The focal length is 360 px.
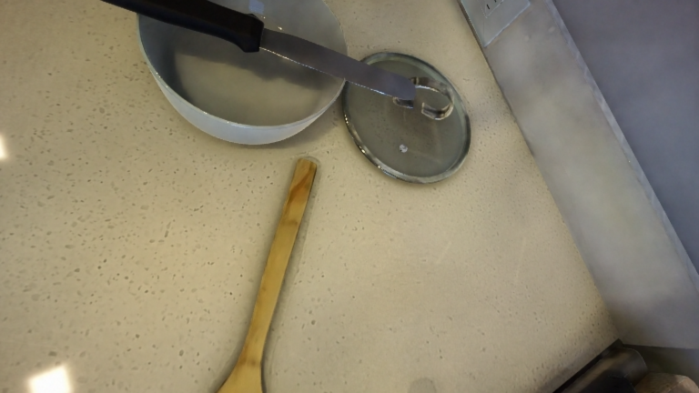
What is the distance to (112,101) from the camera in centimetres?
31.7

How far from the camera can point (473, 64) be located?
0.506 metres

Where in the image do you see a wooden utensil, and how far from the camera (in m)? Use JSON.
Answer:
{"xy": [305, 168], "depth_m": 0.357}

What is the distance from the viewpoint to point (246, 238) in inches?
12.80

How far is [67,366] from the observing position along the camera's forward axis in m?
0.255

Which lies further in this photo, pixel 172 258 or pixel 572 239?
pixel 572 239

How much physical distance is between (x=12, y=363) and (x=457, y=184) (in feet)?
1.406

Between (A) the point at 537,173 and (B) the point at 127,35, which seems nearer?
(B) the point at 127,35

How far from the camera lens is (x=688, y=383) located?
0.391 m

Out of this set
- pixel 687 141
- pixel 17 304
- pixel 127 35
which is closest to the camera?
pixel 17 304

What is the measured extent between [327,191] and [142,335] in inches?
7.87

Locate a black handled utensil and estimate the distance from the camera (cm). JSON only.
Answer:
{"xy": [226, 20], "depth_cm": 28.9}

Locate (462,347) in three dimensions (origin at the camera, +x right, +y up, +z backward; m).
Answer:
(0.118, -0.157, -0.373)

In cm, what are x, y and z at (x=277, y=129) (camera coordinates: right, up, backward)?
(-6.0, 5.5, -29.6)

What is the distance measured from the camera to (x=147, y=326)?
0.916 ft

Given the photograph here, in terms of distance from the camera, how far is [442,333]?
14.52 inches

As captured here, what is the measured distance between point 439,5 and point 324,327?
1.524 feet

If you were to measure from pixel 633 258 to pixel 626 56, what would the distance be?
0.230 metres

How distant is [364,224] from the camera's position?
0.372 metres
